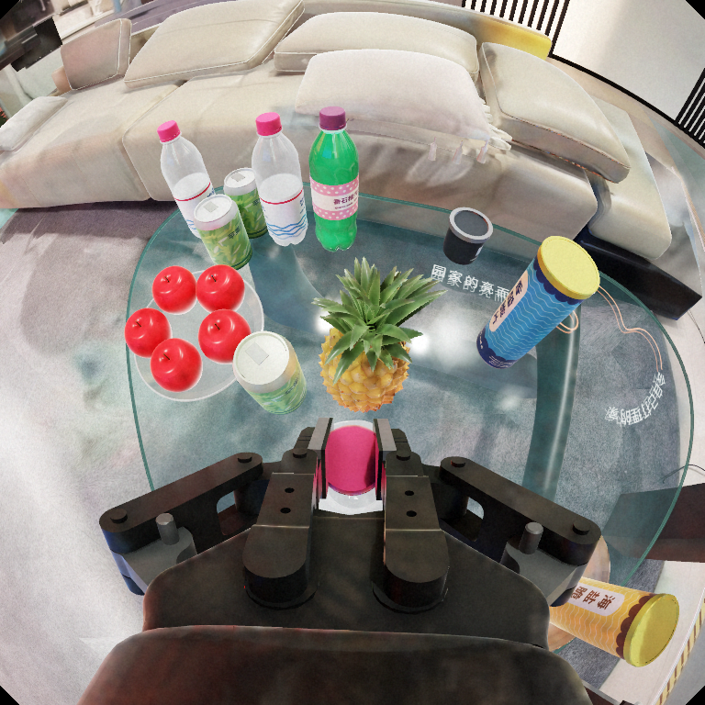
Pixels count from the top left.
Let me know the depth of the pineapple at pixel column 365, row 378. In mm, please. Answer: 313 millimeters.
Please report the distance between the lens and the green soda bottle at pixel column 338, row 205. In mm, please. Answer: 407 millimeters.
Tell me the distance from the camera to the water bottle at pixel column 289, row 226. In mm, please. Answer: 461 millimeters.
Next, the distance between the blue chips can at pixel column 538, row 304 and the green can at pixel column 269, row 371. In mm, please. Answer: 273 millimeters.
Need depth of the sofa cushion at pixel column 517, row 109 from the camera. In mm, please. Answer: 560 millimeters.
what's the real distance the pineapple at pixel column 365, row 378 to the spot at column 41, row 320
In mm, please. Answer: 1354 millimeters.
Any idea how far the spot at column 145, row 220 is from the water bottle at pixel column 289, row 226? In mm, please. Answer: 985 millimeters.
Measure the red apple at pixel column 223, row 288 to the green soda bottle at pixel column 338, row 205, straight line. In mm, please. Answer: 183 millimeters.
